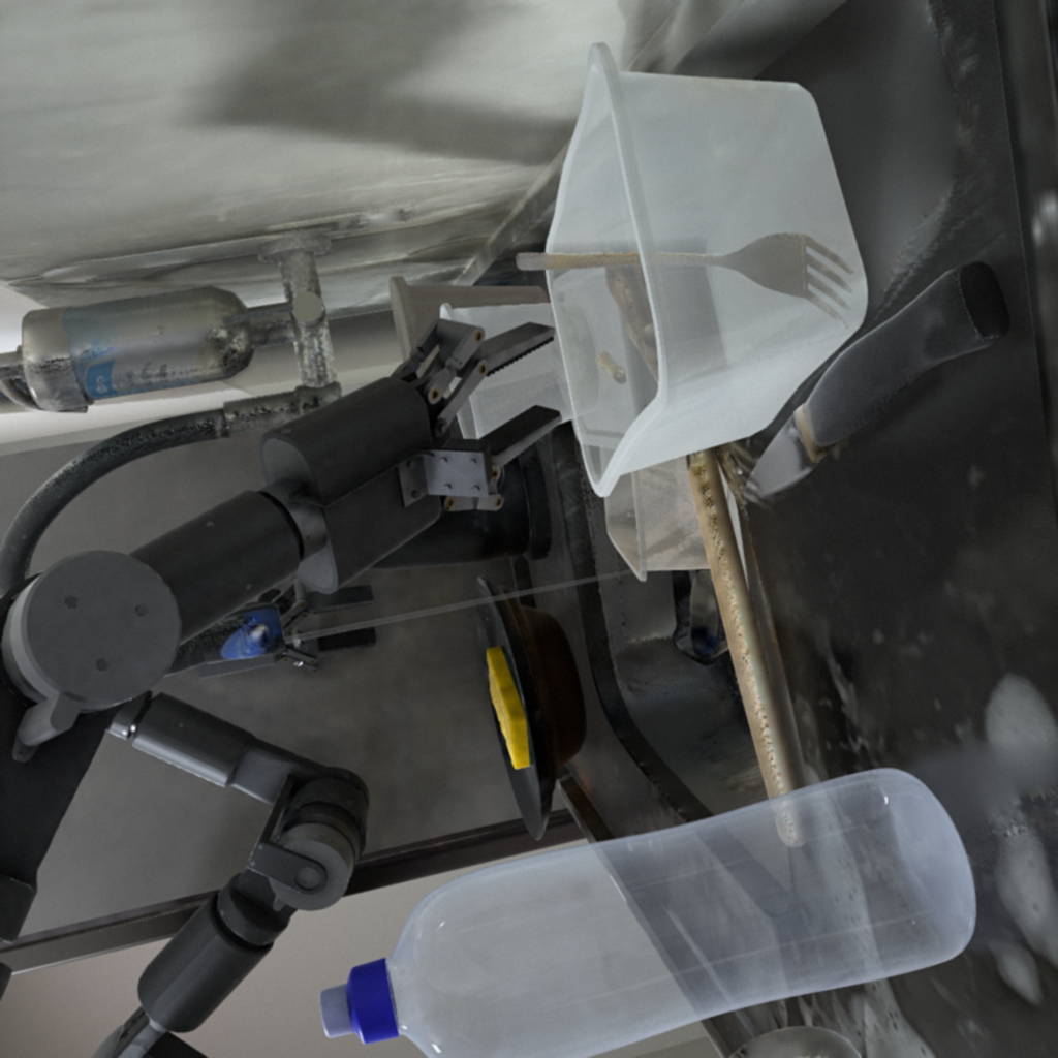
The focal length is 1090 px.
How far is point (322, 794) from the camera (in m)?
1.055
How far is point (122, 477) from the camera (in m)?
1.196
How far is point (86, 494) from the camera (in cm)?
119.1
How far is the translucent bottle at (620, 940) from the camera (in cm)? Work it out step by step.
Actual size ≈ 20.0 cm
Endpoints: (391, 999), (965, 853)
Apparent size = sqrt((965 - 391)^2 + (999 - 853)^2) = 592 px
Distance = focal length * actual size / apparent size = 1090 * 20.0 / 592 = 36.8 cm
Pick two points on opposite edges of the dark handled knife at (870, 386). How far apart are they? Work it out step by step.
Actual size ≈ 2.4 cm
Endpoints: (844, 350), (885, 407)
Apparent size = sqrt((885 - 844)^2 + (407 - 350)^2) = 70 px
